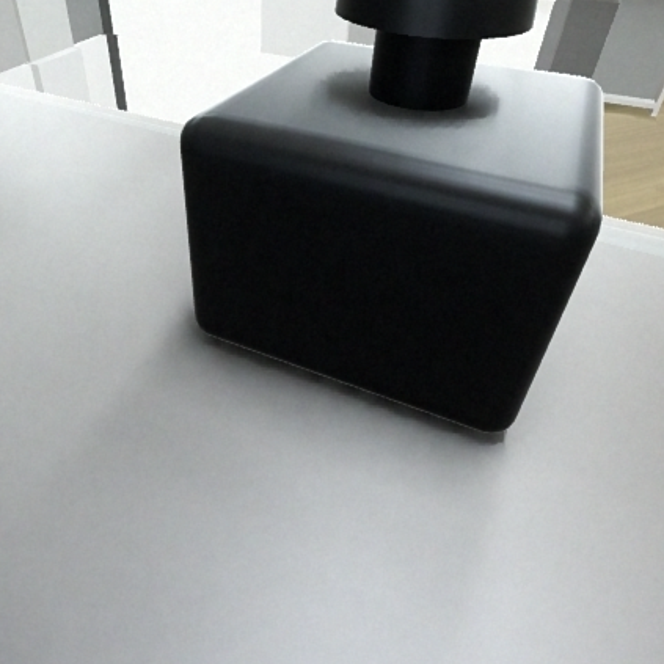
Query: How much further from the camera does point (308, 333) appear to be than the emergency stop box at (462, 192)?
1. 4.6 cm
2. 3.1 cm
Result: 2
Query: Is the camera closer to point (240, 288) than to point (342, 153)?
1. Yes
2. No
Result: 2
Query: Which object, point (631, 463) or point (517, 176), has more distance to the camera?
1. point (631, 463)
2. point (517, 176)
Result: 1
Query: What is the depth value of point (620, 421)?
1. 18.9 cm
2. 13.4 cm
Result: 2
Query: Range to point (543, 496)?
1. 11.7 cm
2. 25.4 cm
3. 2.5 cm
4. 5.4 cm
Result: 1
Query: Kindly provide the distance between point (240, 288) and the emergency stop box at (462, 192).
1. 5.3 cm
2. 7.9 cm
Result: 1
